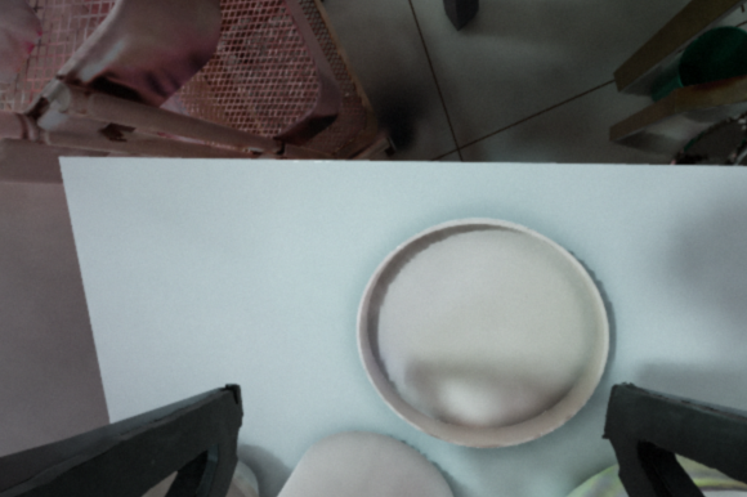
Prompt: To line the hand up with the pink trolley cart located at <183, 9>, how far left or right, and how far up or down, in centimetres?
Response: 16.0 left, 17.1 up

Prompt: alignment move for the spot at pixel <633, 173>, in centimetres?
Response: 7.2 right, 5.4 up

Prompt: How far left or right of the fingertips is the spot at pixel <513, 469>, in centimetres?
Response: 4.8 right

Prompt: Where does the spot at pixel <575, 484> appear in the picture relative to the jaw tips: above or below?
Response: below

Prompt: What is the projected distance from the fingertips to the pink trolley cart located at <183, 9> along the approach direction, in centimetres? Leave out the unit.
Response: 25.5

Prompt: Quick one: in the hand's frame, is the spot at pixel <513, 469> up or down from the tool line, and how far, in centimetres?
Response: 6.7 down

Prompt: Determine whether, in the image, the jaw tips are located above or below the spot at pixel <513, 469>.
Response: above

